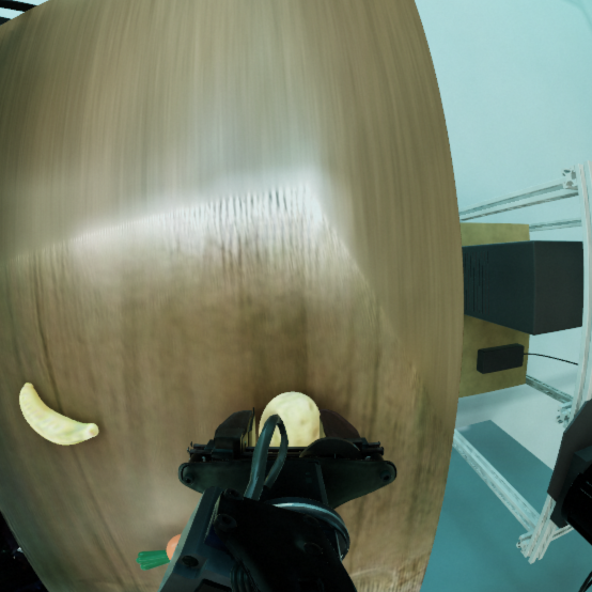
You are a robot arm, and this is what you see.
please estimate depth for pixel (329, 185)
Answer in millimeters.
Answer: Maybe 197 millimeters.
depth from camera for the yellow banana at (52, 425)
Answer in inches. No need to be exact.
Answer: Around 7 inches.
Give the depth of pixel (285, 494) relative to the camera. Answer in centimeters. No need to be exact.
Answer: 11 centimeters or so.
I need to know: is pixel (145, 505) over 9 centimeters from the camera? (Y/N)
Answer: Y
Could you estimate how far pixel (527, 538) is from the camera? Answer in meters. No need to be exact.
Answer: Depth: 0.28 meters.
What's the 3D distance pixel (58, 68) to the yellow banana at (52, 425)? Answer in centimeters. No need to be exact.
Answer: It's about 28 centimeters.
